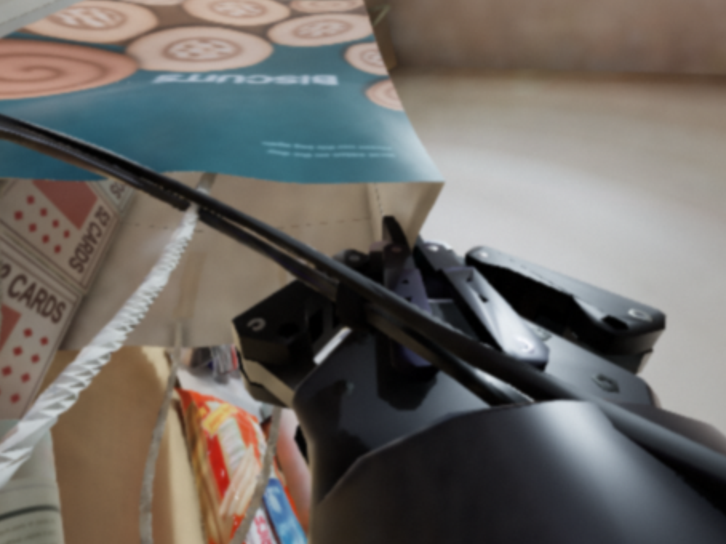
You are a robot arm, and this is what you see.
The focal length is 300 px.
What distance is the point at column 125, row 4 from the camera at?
Roughly 7.4 inches
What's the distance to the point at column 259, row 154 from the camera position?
Roughly 3.6 inches
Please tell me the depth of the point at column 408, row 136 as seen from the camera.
Roughly 4.5 inches
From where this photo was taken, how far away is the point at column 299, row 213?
Roughly 9.4 inches
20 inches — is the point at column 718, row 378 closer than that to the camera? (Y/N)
N
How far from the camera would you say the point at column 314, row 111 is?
Roughly 4.6 inches
